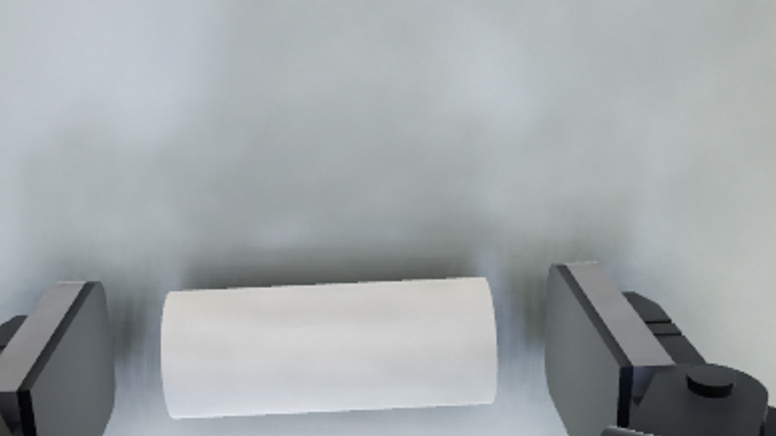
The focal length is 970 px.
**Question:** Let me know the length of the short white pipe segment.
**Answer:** 1.9 inches

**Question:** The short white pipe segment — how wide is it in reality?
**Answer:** 0.7 inches

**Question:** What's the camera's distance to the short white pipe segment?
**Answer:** 5.5 inches

